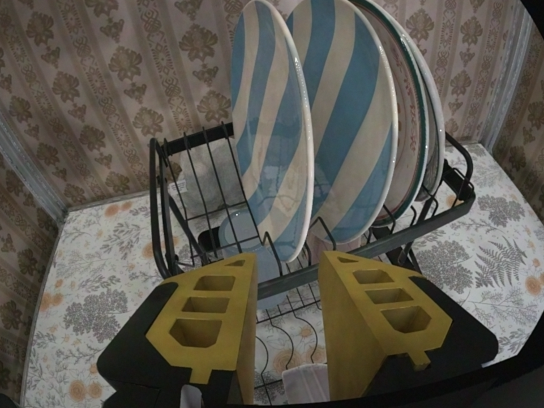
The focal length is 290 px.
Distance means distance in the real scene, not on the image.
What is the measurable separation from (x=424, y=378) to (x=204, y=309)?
0.179 ft

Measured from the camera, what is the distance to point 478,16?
0.416m

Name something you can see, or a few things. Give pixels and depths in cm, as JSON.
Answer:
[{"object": "black dish rack", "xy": [275, 287], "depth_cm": 18.9}]

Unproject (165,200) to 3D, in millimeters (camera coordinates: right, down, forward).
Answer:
(-97, -3, 253)

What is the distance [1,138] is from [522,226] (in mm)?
1144

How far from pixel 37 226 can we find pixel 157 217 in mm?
636

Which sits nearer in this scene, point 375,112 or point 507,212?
point 375,112

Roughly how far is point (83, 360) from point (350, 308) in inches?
20.63

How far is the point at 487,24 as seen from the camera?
0.426m

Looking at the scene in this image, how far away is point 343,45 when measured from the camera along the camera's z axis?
6.83 inches

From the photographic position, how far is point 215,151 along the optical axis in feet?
1.687

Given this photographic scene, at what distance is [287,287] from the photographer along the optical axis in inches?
7.62

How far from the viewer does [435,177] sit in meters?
0.190

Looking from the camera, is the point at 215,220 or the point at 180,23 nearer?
the point at 180,23

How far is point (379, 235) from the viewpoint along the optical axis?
45.0cm

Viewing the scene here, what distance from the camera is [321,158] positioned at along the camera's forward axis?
23.8cm

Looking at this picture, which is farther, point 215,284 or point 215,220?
point 215,220

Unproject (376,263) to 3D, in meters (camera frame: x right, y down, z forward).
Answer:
(0.033, 0.019, 0.086)
